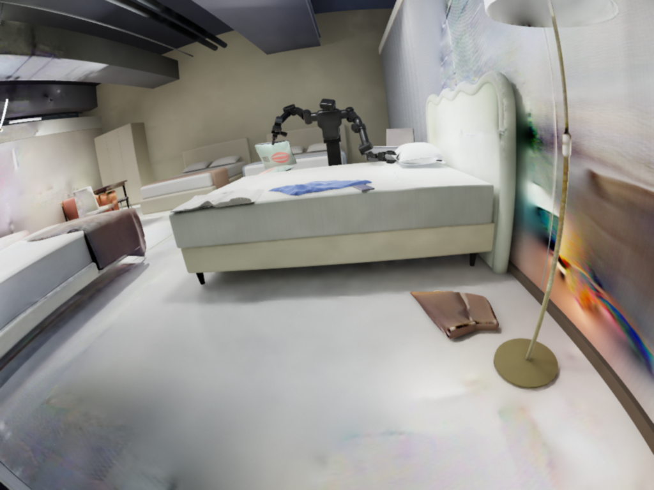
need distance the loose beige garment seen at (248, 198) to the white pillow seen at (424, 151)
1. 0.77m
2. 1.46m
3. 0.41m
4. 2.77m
2
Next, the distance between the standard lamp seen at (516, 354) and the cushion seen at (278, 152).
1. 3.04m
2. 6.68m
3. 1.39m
1
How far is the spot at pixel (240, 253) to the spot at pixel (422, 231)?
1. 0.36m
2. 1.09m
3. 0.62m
2
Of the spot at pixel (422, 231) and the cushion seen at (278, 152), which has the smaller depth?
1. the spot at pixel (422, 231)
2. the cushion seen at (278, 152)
1
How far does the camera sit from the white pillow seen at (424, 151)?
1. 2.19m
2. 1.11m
1
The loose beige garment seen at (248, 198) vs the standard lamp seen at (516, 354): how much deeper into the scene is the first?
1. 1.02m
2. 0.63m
2
